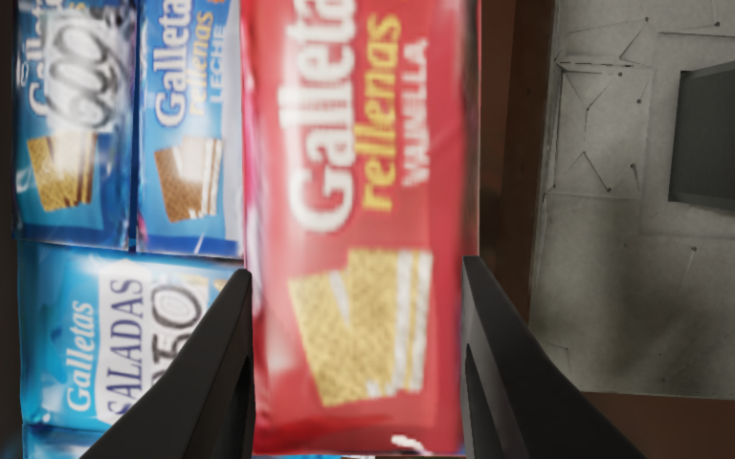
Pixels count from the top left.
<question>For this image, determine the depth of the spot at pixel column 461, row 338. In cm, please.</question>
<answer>13 cm</answer>
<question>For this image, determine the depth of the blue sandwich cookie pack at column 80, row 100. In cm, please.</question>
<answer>26 cm</answer>
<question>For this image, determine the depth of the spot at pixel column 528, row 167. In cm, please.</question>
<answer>78 cm</answer>
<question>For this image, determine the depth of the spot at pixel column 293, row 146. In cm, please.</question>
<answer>13 cm</answer>
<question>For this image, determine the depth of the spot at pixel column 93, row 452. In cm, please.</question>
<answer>9 cm</answer>
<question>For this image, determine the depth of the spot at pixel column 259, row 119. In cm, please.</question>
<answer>13 cm</answer>
